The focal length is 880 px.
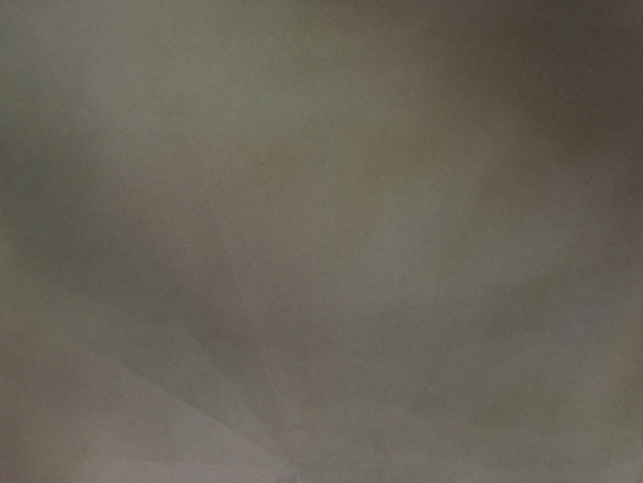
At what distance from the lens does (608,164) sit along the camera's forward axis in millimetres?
72

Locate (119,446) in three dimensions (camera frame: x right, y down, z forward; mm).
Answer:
(-17, 17, 74)

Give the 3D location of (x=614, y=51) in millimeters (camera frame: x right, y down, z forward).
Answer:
(24, -16, 72)

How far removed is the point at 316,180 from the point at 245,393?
0.060 feet

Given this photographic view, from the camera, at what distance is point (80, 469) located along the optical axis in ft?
0.24

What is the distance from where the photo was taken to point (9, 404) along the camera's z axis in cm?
7.4

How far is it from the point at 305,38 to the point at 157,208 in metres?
0.02

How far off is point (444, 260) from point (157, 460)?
0.03m

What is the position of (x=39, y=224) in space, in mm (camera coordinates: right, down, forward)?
(-23, -1, 72)

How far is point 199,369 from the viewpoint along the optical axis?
73 millimetres

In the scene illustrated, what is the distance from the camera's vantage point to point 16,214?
7.2 centimetres

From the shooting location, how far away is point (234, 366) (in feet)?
0.24

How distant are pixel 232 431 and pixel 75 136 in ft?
0.09

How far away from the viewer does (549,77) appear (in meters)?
0.07

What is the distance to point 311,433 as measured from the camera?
0.07 m

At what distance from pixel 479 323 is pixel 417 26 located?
0.03 m

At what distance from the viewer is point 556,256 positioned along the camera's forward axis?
0.236 ft
